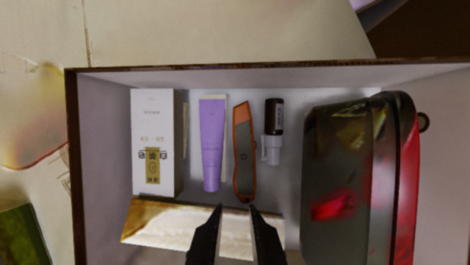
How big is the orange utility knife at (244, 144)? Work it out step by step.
Physical size ≈ 14.4 cm
Edge pixels: (244, 101), (244, 203)
Size in pixels = 203 − 101 = 102 px
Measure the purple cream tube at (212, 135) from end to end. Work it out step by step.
Physical size ≈ 12.0 cm
Edge pixels: (212, 99), (212, 192)
Size in pixels = 192 − 99 = 93 px
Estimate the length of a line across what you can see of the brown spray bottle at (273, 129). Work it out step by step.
Physical size ≈ 2.5 cm
Edge pixels: (264, 128), (283, 131)
Size in pixels = √((283 − 264)² + (131 − 128)²) = 19 px
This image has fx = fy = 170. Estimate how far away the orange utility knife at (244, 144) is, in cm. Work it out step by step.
Depth = focal length × physical size ÷ size in pixels = 170 × 14.4 ÷ 102 = 24.0 cm
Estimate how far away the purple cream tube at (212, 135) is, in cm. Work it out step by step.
Depth = focal length × physical size ÷ size in pixels = 170 × 12.0 ÷ 93 = 21.9 cm
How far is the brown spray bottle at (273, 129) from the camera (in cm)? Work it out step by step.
Depth = focal length × physical size ÷ size in pixels = 170 × 2.5 ÷ 19 = 22.4 cm
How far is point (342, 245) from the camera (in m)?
0.151
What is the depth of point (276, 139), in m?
0.219
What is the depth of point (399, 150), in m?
0.125
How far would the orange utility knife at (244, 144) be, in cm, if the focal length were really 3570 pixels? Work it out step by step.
Depth = focal length × physical size ÷ size in pixels = 3570 × 14.4 ÷ 102 = 504.0 cm
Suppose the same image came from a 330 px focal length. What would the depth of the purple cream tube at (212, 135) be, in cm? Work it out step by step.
Depth = focal length × physical size ÷ size in pixels = 330 × 12.0 ÷ 93 = 42.6 cm
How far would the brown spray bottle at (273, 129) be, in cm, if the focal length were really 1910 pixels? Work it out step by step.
Depth = focal length × physical size ÷ size in pixels = 1910 × 2.5 ÷ 19 = 251.3 cm
